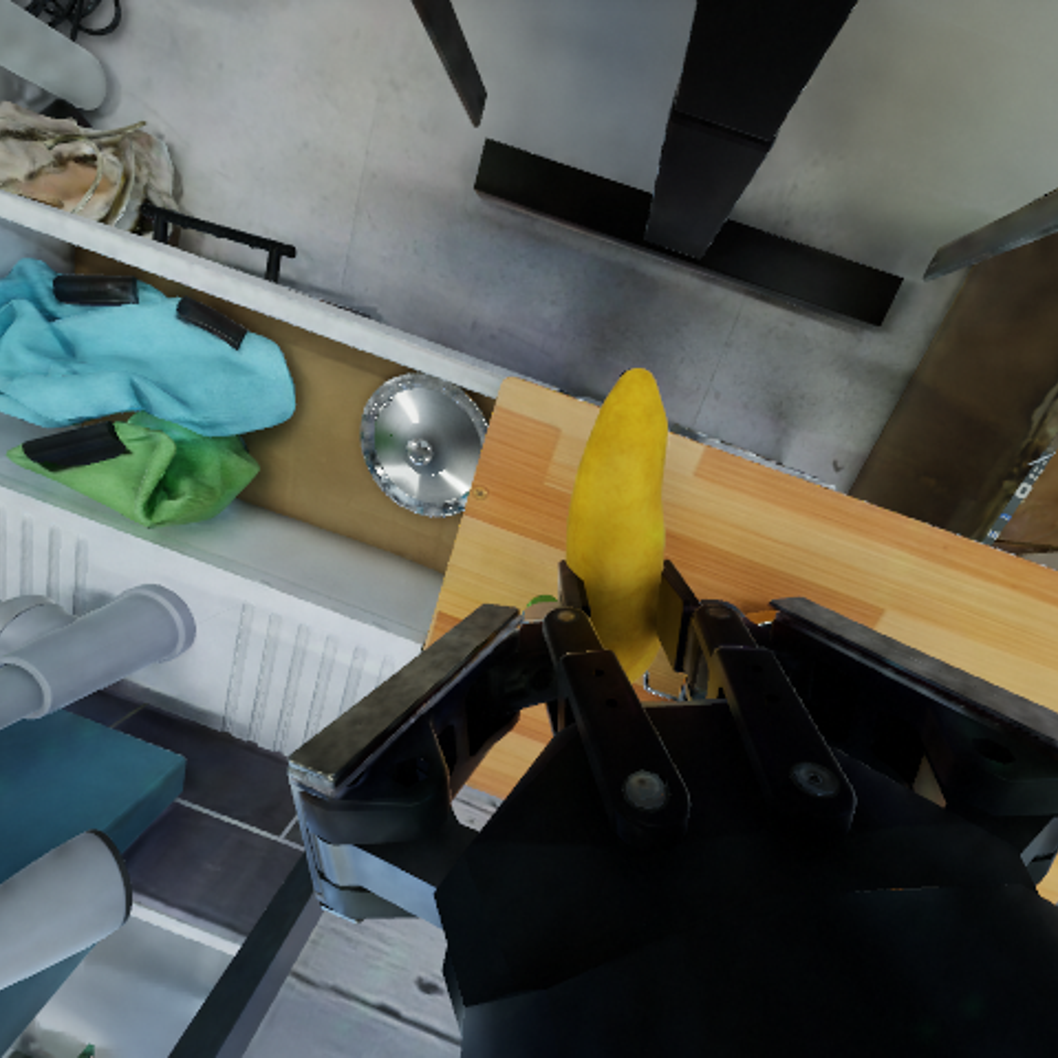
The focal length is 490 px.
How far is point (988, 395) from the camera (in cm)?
51.4
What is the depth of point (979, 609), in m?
0.244
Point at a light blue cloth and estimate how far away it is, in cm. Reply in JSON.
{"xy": [18, 336], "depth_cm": 29.8}
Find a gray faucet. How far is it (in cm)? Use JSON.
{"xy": [29, 909], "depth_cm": 16.0}
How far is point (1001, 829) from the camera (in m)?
0.079
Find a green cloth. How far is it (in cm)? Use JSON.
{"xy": [148, 488], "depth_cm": 28.2}
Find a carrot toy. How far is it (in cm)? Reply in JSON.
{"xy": [605, 538], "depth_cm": 14.4}
